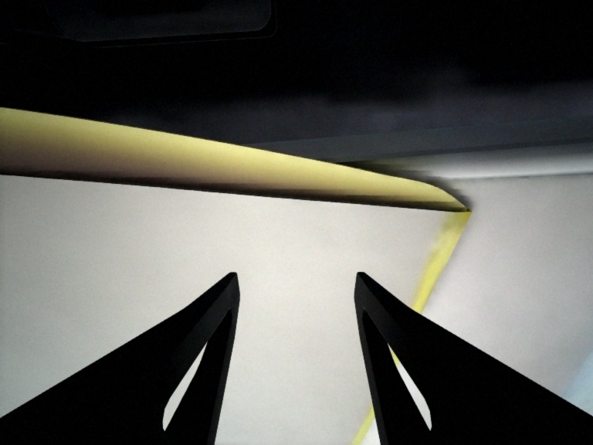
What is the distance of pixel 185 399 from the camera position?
3.39 inches

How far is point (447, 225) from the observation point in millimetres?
172

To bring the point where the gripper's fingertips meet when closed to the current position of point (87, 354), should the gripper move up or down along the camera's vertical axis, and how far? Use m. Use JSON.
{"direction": "down", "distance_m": 0.087}

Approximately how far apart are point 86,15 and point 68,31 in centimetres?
6.0

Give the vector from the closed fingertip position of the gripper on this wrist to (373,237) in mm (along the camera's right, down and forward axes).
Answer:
(50, -16, 61)

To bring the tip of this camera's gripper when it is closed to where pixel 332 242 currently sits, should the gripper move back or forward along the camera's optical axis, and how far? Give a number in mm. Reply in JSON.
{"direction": "forward", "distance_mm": 62}

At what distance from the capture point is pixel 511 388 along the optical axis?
0.047 m

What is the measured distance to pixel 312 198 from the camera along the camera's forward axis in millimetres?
165

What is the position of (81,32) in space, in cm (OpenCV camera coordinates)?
(-46.3, -40.8, 58.4)

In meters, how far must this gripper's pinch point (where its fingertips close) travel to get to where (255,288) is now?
0.089

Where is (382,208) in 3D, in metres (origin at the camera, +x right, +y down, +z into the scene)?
(0.053, -0.008, 0.166)

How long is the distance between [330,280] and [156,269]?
0.122m

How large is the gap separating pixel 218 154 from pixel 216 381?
11.2 cm

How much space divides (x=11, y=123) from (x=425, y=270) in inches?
10.25

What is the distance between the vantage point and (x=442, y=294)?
212 millimetres

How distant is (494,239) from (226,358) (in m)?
0.189

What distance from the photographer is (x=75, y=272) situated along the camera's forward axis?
188 mm

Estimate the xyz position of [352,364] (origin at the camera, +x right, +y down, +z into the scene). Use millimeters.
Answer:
(50, 126, 242)

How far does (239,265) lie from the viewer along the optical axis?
18.6 cm

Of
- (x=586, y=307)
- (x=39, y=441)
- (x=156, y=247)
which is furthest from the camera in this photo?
(x=586, y=307)

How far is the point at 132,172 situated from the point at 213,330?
119 millimetres

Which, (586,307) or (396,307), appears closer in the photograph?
(396,307)

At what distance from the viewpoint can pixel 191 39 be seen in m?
0.661

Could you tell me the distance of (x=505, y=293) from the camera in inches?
8.35

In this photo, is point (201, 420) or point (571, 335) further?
point (571, 335)

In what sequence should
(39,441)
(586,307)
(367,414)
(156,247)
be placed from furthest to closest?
(367,414) → (586,307) → (156,247) → (39,441)
